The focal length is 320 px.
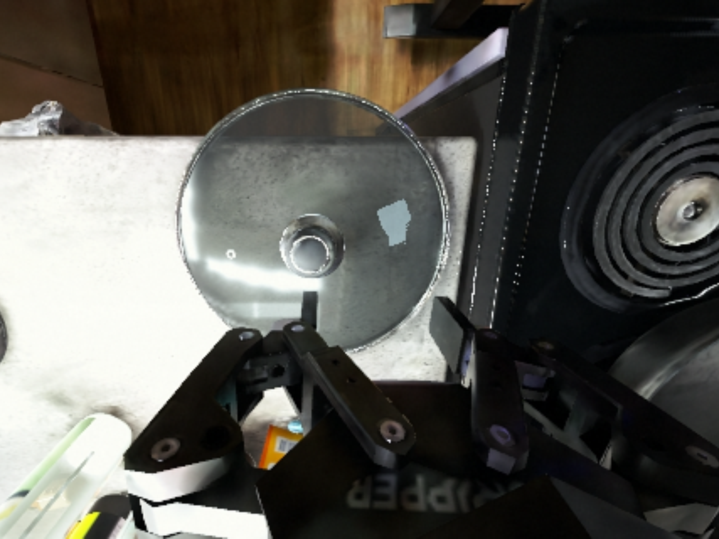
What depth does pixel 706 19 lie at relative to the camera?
0.233 meters

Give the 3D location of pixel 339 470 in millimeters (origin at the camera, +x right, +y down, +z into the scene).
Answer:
(-5, 44, 69)

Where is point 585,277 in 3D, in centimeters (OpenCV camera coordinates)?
(19.4, 0.7, 29.2)

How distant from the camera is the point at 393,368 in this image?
0.370 metres

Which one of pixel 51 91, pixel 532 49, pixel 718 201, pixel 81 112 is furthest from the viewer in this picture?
pixel 81 112

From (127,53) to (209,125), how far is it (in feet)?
1.033

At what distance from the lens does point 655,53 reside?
0.802 feet

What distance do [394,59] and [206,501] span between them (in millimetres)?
1213

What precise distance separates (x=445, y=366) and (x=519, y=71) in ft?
0.956

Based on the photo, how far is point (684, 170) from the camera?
10.30 inches

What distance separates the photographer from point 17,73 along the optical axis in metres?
0.615

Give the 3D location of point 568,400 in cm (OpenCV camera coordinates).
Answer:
(7.3, 4.7, 11.9)

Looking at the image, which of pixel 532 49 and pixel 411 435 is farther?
pixel 532 49

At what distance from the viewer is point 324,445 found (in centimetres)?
7.6

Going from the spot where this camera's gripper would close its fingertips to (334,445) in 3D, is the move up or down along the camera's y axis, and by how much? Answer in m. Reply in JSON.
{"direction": "down", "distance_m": 0.023}

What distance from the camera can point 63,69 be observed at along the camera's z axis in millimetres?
729

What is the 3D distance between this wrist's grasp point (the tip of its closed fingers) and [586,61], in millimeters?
239

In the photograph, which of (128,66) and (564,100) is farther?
(128,66)

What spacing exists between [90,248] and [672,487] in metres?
0.412

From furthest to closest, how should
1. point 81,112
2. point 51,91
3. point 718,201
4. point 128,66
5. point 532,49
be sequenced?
point 128,66
point 81,112
point 51,91
point 718,201
point 532,49

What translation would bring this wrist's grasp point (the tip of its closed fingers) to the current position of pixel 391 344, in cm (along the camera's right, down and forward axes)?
(2.7, 6.5, 18.6)

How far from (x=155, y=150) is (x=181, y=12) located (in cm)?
101.2

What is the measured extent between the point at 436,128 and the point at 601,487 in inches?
17.35

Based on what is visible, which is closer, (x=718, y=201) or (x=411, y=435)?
(x=411, y=435)

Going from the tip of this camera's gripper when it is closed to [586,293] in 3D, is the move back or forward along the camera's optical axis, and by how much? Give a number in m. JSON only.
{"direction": "forward", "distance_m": 0.125}

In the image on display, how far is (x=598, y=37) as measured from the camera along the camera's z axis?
237mm

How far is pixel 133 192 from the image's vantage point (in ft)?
0.929
